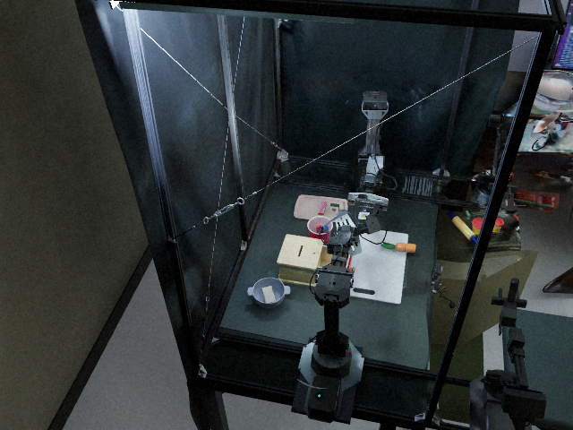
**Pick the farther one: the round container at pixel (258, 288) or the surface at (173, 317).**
the round container at pixel (258, 288)

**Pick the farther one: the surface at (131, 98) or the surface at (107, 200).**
the surface at (107, 200)

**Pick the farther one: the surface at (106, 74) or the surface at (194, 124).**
the surface at (194, 124)

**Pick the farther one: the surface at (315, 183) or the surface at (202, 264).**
the surface at (315, 183)

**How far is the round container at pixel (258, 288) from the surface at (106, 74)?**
1.16 metres

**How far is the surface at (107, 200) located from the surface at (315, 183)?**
0.99 metres

